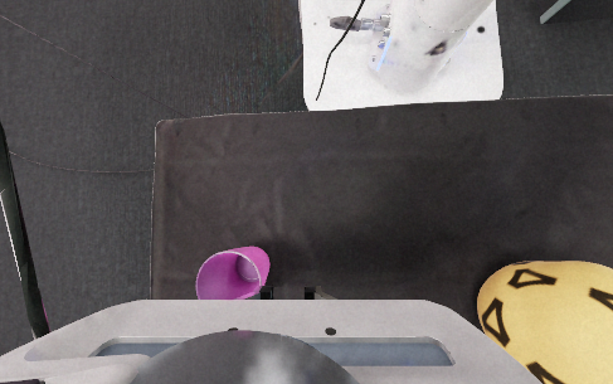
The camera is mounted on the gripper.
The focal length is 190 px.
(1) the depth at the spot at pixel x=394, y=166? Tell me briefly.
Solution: Measured from the camera, the spot at pixel x=394, y=166 is 297 mm away.
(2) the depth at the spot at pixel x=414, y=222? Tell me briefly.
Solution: Measured from the camera, the spot at pixel x=414, y=222 is 288 mm away.
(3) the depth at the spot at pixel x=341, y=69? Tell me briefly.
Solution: Measured from the camera, the spot at pixel x=341, y=69 is 466 mm away.
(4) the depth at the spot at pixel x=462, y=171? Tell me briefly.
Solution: Measured from the camera, the spot at pixel x=462, y=171 is 292 mm away.
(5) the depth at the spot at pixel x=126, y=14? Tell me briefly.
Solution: Measured from the camera, the spot at pixel x=126, y=14 is 1005 mm away.
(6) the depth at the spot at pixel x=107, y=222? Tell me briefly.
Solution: Measured from the camera, the spot at pixel x=107, y=222 is 896 mm away.
